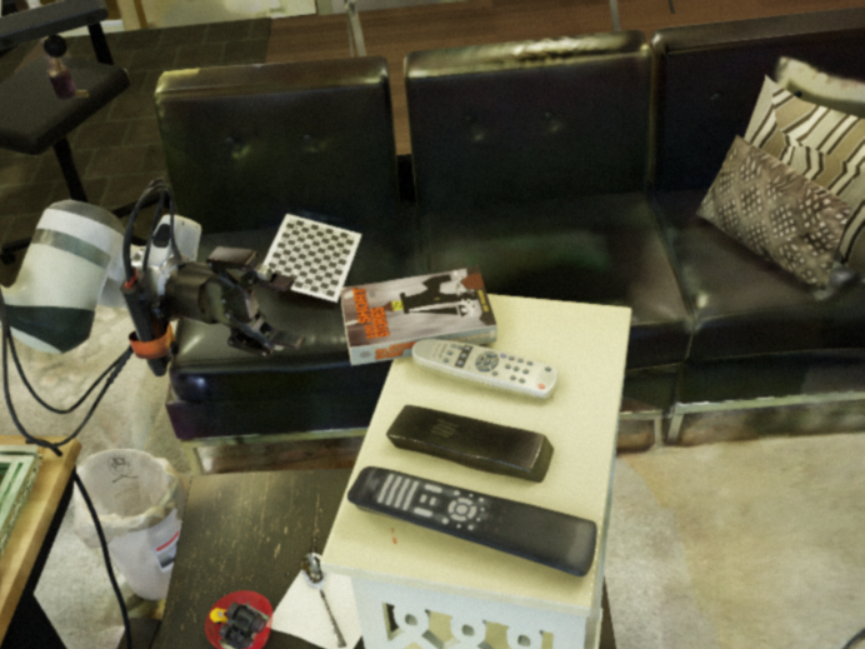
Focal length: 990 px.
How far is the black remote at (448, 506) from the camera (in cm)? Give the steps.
Physical span ~ 23.9 cm
Endpoints: (356, 479), (594, 551)
Span in pixels = sqrt((594 - 356)**2 + (551 - 479)**2) = 249 px
Depth = focal length * physical span / span in pixels = 990 * 23.9 / 249 = 95.0 cm
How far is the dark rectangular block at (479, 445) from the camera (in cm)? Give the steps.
Physical span ~ 17.1 cm
Endpoints: (390, 425), (551, 461)
Span in pixels = sqrt((551 - 390)**2 + (461 - 425)**2) = 165 px
Depth = focal length * physical span / span in pixels = 990 * 17.1 / 165 = 102.6 cm
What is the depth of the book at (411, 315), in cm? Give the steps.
Physical span ~ 17.1 cm
Endpoints: (345, 327), (489, 303)
Span in pixels = sqrt((489 - 345)**2 + (327 - 303)**2) = 146 px
Depth = focal length * physical span / span in pixels = 990 * 17.1 / 146 = 116.0 cm
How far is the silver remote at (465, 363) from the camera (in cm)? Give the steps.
Physical span ~ 16.5 cm
Endpoints: (412, 352), (558, 383)
Span in pixels = sqrt((558 - 412)**2 + (383 - 352)**2) = 149 px
Depth = focal length * physical span / span in pixels = 990 * 16.5 / 149 = 109.6 cm
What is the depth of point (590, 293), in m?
2.309
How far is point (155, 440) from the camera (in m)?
2.702
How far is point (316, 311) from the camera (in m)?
2.394
